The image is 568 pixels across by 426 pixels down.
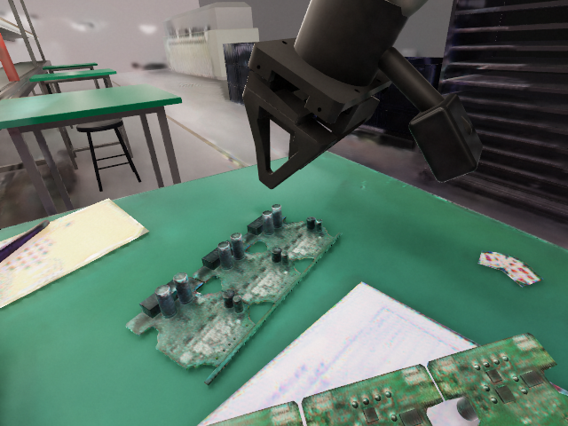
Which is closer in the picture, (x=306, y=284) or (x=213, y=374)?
(x=213, y=374)

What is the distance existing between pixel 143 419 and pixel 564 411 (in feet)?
0.649

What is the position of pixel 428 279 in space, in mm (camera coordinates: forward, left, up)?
(250, -114, -52)

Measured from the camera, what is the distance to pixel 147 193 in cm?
42.3

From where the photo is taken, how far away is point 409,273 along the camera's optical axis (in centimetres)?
25.6

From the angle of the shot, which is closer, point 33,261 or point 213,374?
point 213,374

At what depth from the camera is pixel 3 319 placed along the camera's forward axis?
0.236 meters

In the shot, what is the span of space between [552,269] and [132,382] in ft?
1.034

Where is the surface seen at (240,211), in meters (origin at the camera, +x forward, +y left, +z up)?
(0.364, 0.050, 0.002)

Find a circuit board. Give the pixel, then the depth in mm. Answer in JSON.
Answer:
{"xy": [177, 308], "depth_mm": 231}

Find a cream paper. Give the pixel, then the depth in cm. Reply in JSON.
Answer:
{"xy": [43, 265], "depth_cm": 28.8}

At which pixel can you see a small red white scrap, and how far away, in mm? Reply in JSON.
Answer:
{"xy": [524, 277], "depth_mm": 243}

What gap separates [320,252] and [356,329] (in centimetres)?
9.0

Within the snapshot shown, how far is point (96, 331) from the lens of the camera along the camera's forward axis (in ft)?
0.724

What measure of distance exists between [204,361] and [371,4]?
220 millimetres

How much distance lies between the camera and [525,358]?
14.9 cm

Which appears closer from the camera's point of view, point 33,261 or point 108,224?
point 33,261

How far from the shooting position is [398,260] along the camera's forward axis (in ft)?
0.892

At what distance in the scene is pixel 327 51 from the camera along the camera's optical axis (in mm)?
181

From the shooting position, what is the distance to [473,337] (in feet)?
0.658
